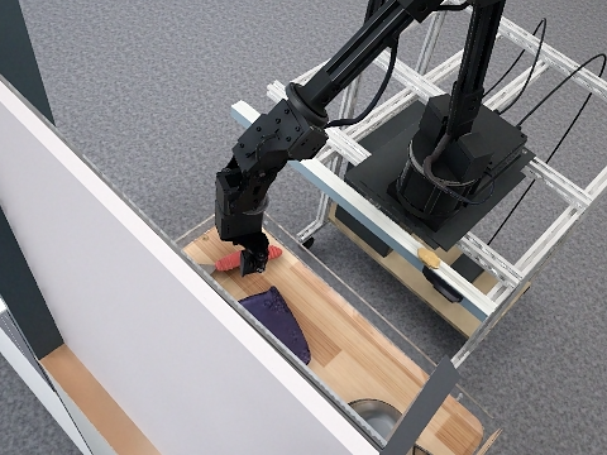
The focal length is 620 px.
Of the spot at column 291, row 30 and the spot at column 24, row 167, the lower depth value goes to the spot at column 24, row 167.
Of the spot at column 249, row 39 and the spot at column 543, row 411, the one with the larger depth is the spot at column 249, row 39.
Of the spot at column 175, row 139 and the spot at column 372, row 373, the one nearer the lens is the spot at column 372, row 373.
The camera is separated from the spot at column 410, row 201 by 0.79m.
